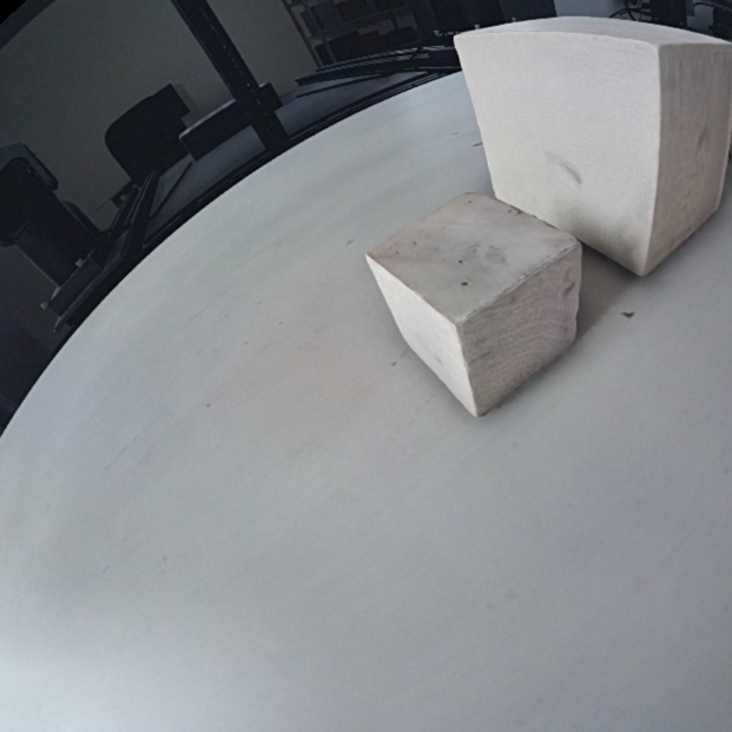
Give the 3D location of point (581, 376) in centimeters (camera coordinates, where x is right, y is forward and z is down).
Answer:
(6.1, 9.3, 0.2)

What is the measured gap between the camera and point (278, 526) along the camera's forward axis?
102 millimetres

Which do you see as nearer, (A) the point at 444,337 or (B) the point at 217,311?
(A) the point at 444,337

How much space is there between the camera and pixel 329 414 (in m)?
0.119

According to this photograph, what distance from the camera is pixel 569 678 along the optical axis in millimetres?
51

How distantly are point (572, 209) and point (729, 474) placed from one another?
10.2cm

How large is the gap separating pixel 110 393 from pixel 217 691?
0.626 feet

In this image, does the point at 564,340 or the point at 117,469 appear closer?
the point at 564,340

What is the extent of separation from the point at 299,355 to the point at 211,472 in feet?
0.184

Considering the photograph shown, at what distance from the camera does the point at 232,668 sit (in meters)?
0.079

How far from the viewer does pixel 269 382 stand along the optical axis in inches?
5.49

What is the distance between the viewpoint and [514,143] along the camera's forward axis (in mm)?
116

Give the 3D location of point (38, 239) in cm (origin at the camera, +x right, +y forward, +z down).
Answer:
(-34.3, 26.4, -14.2)

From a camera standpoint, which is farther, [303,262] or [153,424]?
[303,262]

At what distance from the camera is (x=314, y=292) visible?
16.1 centimetres

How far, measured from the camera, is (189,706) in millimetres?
73

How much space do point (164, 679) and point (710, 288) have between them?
0.784ft
